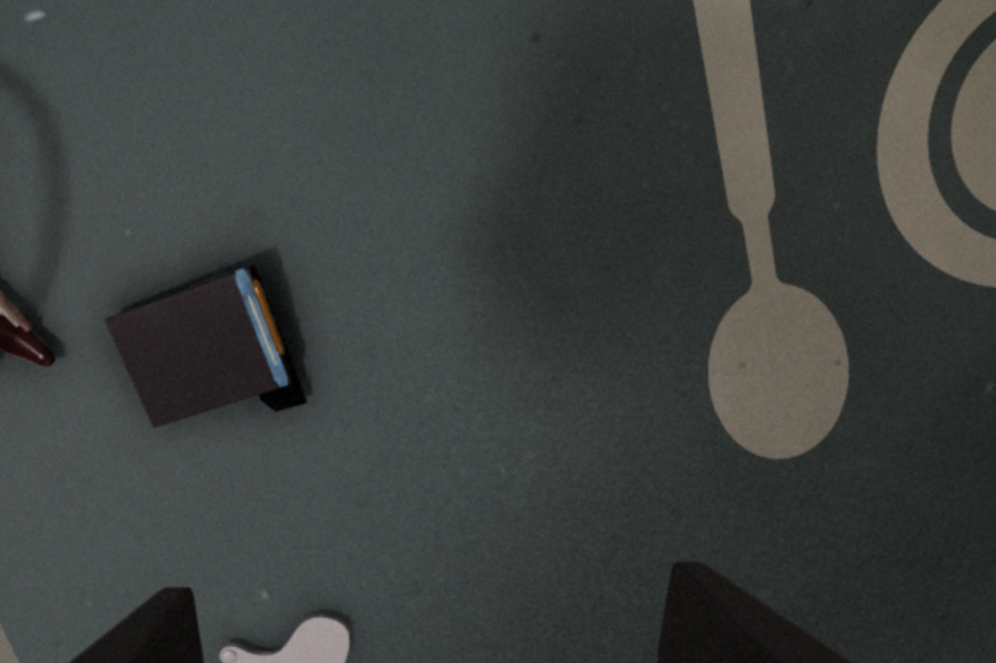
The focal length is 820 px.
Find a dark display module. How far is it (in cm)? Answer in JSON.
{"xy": [211, 335], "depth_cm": 16.4}
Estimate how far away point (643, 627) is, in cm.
19.5
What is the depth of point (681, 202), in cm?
16.7
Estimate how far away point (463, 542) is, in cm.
18.7
